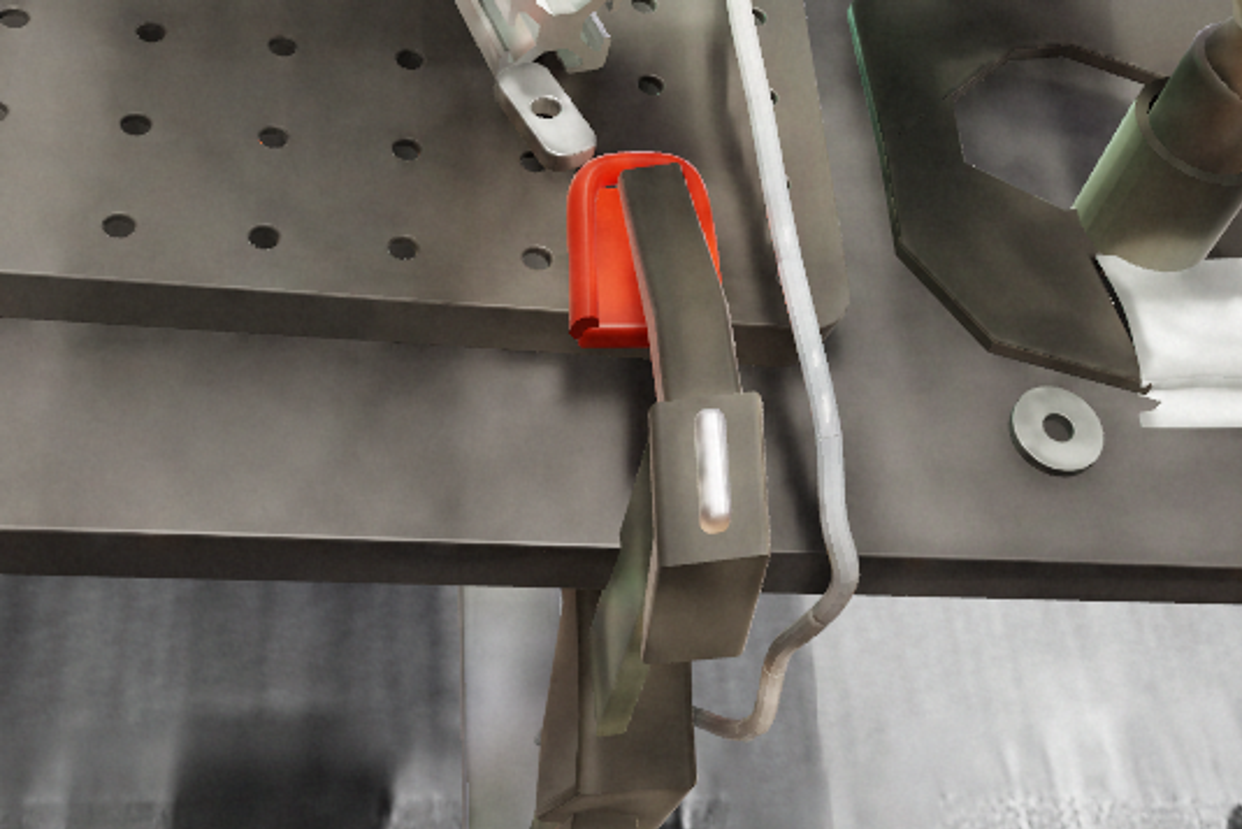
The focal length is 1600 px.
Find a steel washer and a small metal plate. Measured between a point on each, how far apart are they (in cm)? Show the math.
Steel washer: pixel (1082, 414), depth ≈ 33.4 cm
Small metal plate: pixel (553, 138), depth ≈ 32.2 cm
Difference in the image plane ≈ 12.2 cm
Depth difference = 33.4 - 32.2 = 1.2 cm
Total distance = √(difference in the image plane² + depth difference²) = √(12.2² + 1.2²) = 12.3 cm
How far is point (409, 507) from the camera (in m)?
0.289
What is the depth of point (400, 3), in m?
0.342
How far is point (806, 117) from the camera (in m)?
0.351
